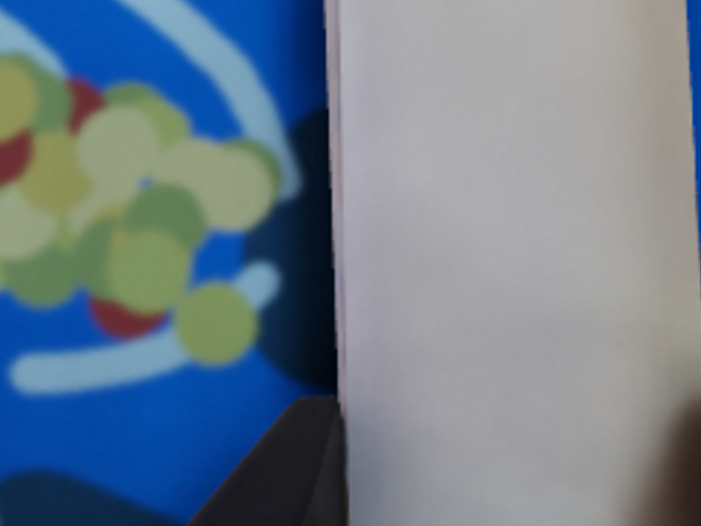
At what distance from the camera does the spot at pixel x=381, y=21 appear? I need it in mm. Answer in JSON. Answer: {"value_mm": 117}
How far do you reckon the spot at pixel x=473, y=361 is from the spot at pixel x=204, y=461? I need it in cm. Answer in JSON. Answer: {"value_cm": 2.9}
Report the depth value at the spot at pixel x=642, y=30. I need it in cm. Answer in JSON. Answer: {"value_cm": 11.6}
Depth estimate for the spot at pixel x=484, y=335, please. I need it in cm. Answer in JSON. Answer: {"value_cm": 11.4}
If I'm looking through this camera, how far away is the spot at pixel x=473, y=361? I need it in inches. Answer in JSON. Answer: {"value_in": 4.5}
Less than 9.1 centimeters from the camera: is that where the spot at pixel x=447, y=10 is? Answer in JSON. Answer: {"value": false}
